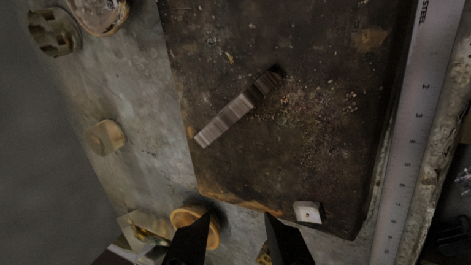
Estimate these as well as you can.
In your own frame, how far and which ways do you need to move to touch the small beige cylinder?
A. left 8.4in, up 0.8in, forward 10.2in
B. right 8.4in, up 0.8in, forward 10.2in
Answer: A. left 8.4in, up 0.8in, forward 10.2in
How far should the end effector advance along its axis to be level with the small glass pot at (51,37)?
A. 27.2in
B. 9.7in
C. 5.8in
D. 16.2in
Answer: B. 9.7in
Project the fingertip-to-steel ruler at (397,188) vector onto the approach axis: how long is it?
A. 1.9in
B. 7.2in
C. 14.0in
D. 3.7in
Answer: D. 3.7in
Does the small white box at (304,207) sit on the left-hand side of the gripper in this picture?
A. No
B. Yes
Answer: A. No
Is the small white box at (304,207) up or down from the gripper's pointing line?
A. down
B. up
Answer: A. down
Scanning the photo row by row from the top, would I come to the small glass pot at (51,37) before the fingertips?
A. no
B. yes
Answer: B. yes
